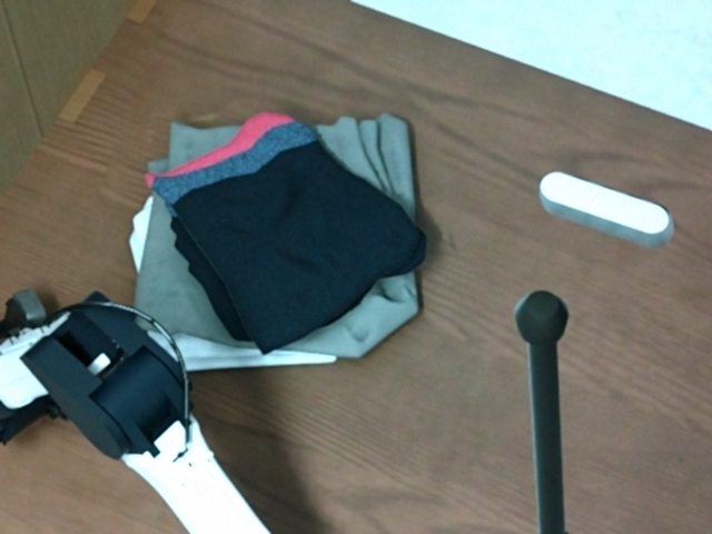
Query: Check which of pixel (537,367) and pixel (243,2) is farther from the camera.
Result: pixel (243,2)
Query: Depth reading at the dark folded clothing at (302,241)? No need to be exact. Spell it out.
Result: two hundred sixty-eight centimetres
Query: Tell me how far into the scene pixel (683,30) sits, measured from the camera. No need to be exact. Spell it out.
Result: two hundred seventy-six centimetres
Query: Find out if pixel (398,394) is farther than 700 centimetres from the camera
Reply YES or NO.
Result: NO
